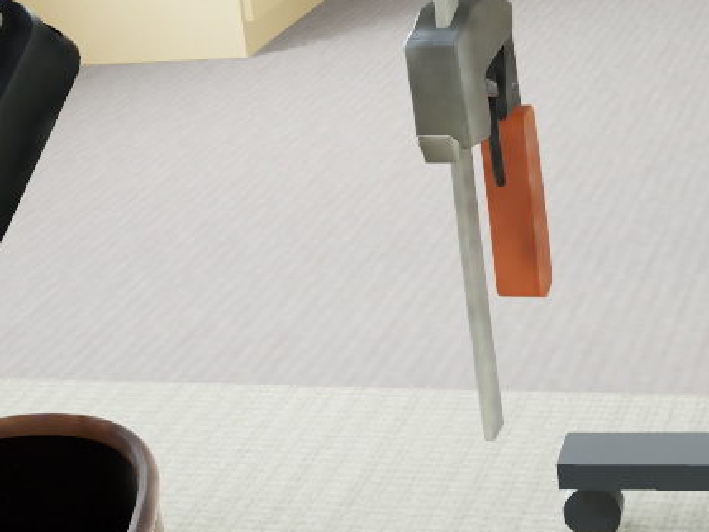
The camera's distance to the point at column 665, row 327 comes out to two hundred fourteen centimetres.
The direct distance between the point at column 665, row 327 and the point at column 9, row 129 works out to one hundred eighty-five centimetres.
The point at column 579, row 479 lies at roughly one hundred sixty-seven centimetres from the camera.
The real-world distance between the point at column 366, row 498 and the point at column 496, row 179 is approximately one hundred fourteen centimetres.
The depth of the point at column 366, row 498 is one hundred eighty-three centimetres.
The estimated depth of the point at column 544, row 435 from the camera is one hundred ninety-one centimetres.
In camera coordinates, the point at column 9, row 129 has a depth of thirty-three centimetres.
